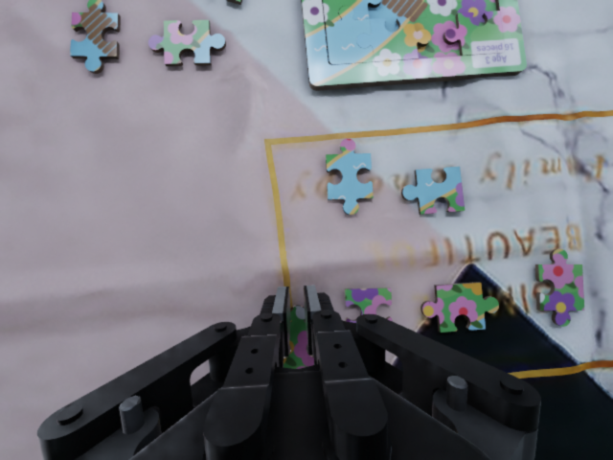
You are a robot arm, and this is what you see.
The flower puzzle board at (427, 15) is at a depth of 18.0 centimetres.
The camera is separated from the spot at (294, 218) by 17.2 centimetres.
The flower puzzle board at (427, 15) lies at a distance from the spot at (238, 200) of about 18.2 centimetres.
